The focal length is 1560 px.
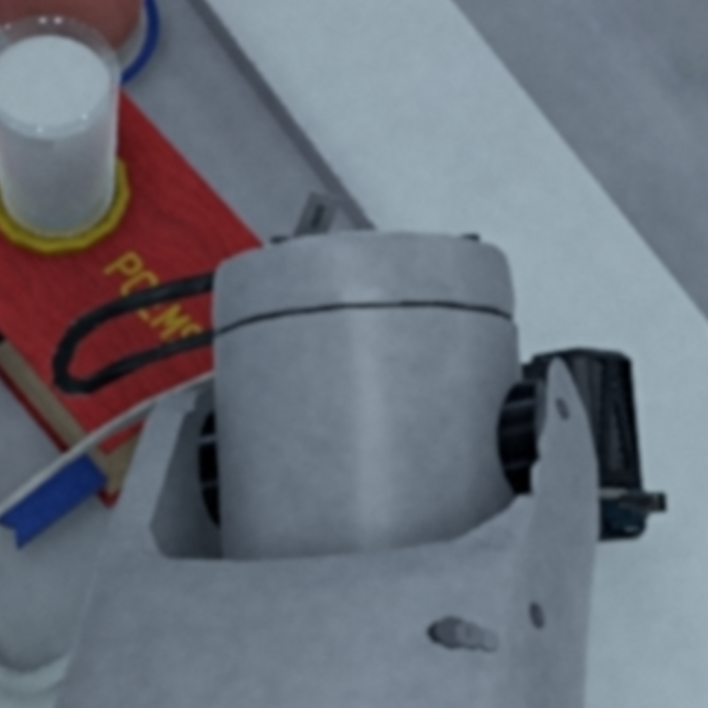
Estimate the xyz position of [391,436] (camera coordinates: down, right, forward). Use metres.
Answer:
(0.019, 0.008, 0.353)

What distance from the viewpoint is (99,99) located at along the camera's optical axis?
0.629m

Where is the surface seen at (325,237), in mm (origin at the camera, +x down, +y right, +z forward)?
(-27, -7, 362)

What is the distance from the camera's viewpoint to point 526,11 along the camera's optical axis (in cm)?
182.4

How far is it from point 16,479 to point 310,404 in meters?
0.396

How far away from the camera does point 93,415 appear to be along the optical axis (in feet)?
2.167

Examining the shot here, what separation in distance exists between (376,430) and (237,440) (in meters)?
0.037

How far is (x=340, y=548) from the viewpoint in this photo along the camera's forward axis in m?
0.350

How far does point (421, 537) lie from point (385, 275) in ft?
0.197

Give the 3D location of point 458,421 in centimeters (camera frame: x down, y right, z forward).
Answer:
(1.5, 2.4, 35.9)

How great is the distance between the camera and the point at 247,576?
32.1 cm

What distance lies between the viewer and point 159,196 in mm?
707

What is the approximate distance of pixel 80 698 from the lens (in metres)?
0.309

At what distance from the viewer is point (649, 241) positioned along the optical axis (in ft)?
5.627

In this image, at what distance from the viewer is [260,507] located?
1.186 feet

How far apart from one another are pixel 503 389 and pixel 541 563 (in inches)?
2.44
